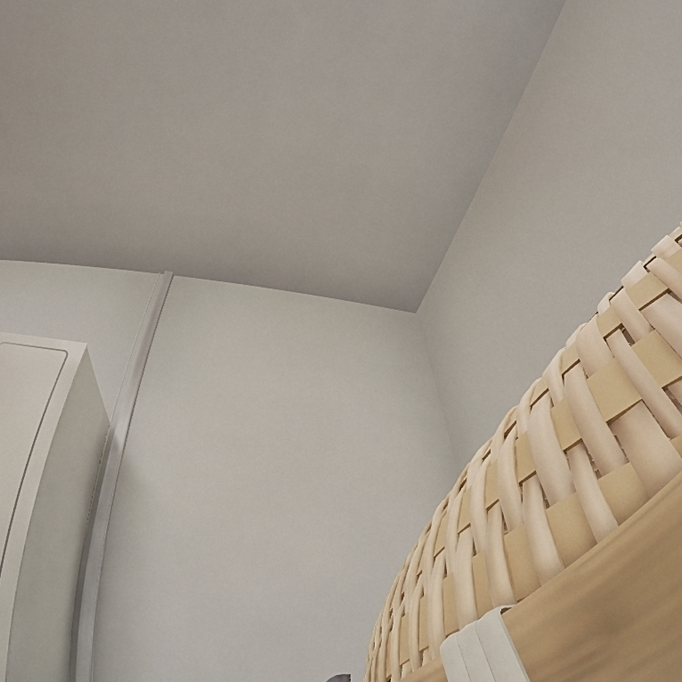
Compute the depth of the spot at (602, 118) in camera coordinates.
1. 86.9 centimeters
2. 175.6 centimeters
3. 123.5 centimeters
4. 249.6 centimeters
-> 3
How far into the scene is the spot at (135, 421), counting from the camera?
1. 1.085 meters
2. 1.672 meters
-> 2
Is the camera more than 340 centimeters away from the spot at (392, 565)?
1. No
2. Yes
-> 1
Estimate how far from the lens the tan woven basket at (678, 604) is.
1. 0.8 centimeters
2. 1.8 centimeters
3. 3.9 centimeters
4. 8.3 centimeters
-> 2
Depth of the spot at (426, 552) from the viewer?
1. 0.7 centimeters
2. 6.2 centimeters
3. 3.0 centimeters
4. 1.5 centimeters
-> 2
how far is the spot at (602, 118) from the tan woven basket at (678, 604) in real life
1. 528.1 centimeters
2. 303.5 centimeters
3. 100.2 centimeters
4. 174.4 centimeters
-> 4
